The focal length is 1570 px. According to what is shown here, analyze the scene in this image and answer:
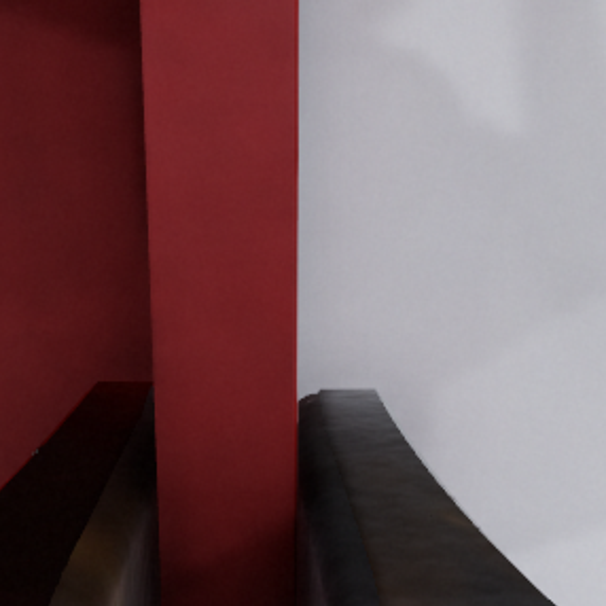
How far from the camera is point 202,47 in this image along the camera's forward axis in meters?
0.079

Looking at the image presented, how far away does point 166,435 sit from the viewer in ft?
0.291

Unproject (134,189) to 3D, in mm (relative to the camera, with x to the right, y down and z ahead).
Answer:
(-13, -9, 120)

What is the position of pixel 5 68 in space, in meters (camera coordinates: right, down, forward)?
(-0.022, -0.017, 0.116)

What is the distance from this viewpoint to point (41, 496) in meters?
0.089

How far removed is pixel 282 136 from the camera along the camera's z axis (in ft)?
0.267

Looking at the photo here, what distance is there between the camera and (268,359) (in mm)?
87

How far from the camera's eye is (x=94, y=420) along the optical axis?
10.0 centimetres

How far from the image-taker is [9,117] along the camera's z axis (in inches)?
4.62

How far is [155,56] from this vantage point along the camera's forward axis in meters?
0.080

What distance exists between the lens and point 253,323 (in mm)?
86
